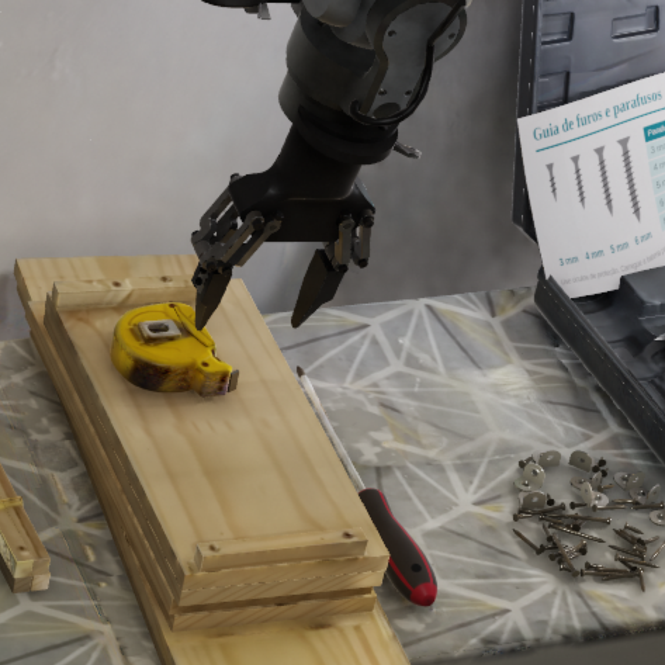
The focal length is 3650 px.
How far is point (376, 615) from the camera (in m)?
2.284
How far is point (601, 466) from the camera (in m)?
2.496
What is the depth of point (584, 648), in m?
2.356
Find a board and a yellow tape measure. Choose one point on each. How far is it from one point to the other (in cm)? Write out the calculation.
Board: at (111, 456), depth: about 231.0 cm
Yellow tape measure: at (138, 349), depth: about 233.2 cm
Difference in the image plane: about 7.0 cm
Depth difference = 233.2 - 231.0 = 2.2 cm
Distance = sqrt(difference in the image plane^2 + depth difference^2) = sqrt(7.0^2 + 2.2^2) = 7.3 cm
